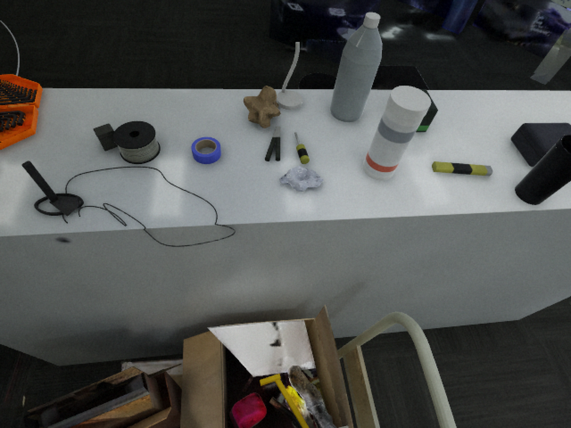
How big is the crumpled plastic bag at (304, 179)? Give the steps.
Real size ≈ 7.3 cm
Endpoints: (288, 172), (317, 186)
Size in pixels = √((317 − 288)² + (186 − 172)²) = 32 px
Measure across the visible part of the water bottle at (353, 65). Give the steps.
Real size ≈ 8.9 cm
Endpoints: (340, 61), (376, 72)
Size in pixels = √((376 − 340)² + (72 − 61)²) = 38 px
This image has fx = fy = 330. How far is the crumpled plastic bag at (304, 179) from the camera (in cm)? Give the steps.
Distance = focal length × real size ÷ size in pixels = 330 × 7.3 ÷ 32 = 75.3 cm
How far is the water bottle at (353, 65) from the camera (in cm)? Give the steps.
Distance = focal length × real size ÷ size in pixels = 330 × 8.9 ÷ 38 = 77.3 cm
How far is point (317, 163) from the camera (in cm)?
78.2
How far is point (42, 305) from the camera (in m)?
0.88
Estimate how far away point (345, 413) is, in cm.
89.3
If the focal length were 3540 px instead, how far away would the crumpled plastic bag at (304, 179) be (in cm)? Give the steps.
Distance = focal length × real size ÷ size in pixels = 3540 × 7.3 ÷ 32 = 807.6 cm
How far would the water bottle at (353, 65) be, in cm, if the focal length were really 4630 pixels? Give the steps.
Distance = focal length × real size ÷ size in pixels = 4630 × 8.9 ÷ 38 = 1084.4 cm
